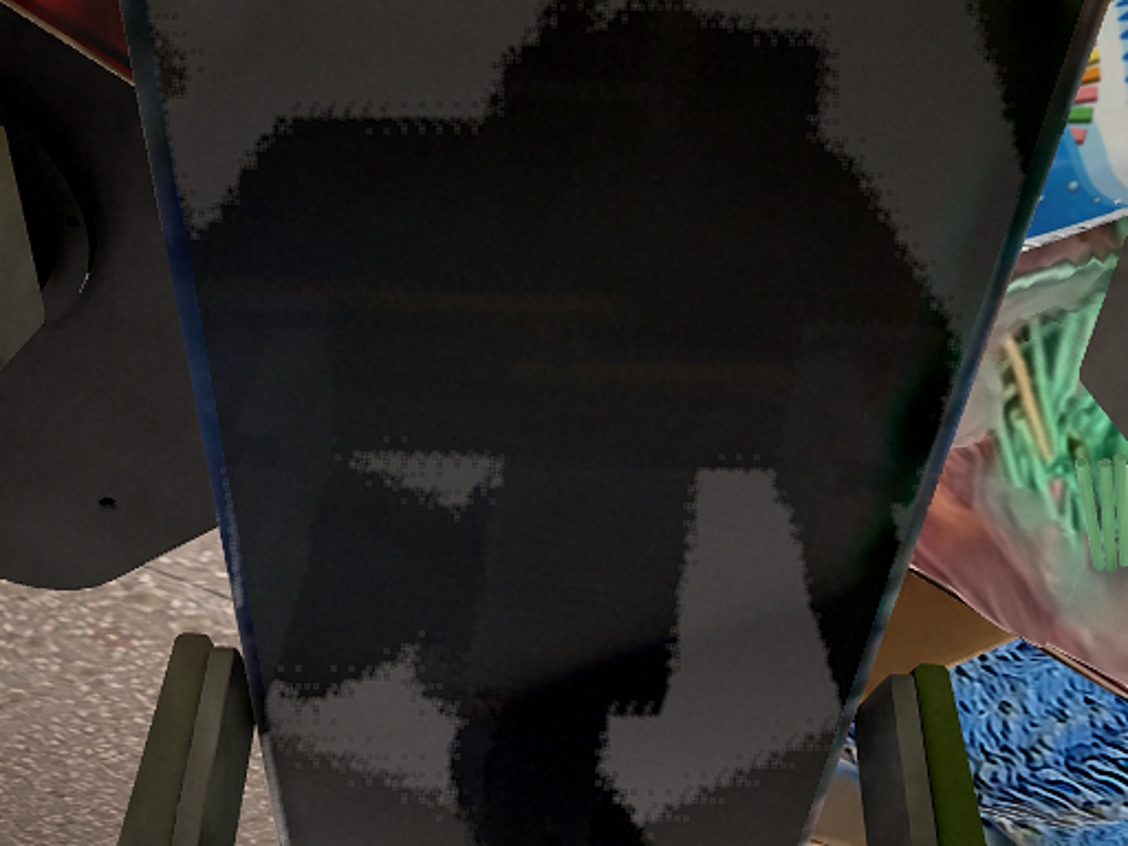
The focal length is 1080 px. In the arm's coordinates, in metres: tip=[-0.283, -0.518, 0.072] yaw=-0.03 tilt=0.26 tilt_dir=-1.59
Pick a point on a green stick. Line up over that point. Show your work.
Green stick: pixel (1091, 507)
Going straight down, the gripper lands at: (574, 211)
Gap right in the picture ≈ 0.191 m
Gap up in the picture ≈ -0.229 m
Picture right, in the arm's axes = (cos(yaw), sin(yaw)) = (cos(-0.03), sin(-0.03)) = (1.000, -0.030)
Picture up, in the arm's axes = (-sin(yaw), cos(yaw)) = (0.030, 1.000)
Move = gap right × picture right + gap up × picture up = 0.191 × (1.000, -0.030) + (-0.229) × (0.030, 1.000) = (0.184, -0.235) m
Goal = tip + move = (-0.283, -0.518) + (0.184, -0.235) = (-0.099, -0.753) m
Distance to move = √(0.184² + (-0.235)²) = 0.298 m
Lined up to begin with (within 0.02 m)? 0.298 ≥ 0.02, so no
